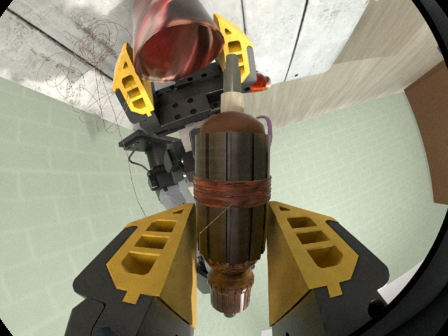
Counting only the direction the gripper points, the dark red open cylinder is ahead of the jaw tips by 13.6 cm.
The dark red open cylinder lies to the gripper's left.
